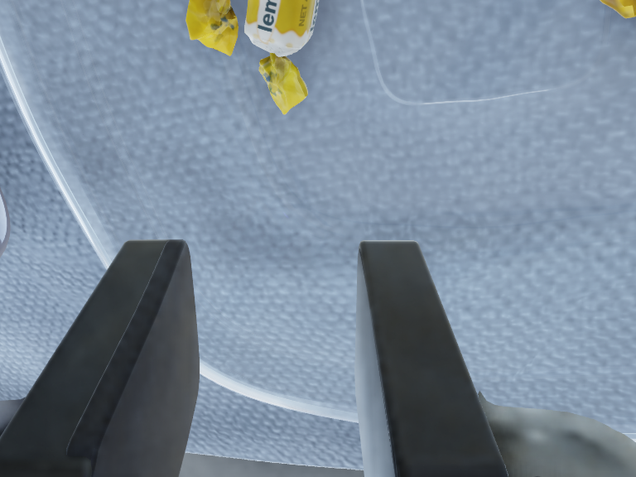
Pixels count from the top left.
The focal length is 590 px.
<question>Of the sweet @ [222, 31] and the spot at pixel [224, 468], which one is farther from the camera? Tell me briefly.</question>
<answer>That would be the spot at pixel [224, 468].</answer>
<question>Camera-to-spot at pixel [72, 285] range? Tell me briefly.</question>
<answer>8.9 inches.</answer>
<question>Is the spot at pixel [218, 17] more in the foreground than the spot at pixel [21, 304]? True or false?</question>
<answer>True.</answer>
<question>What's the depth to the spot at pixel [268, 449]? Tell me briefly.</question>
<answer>Somewhere near 9.9 inches.</answer>
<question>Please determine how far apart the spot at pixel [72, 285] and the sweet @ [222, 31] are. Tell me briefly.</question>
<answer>Around 5.1 inches.</answer>
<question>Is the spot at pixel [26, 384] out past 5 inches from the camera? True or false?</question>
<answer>True.</answer>
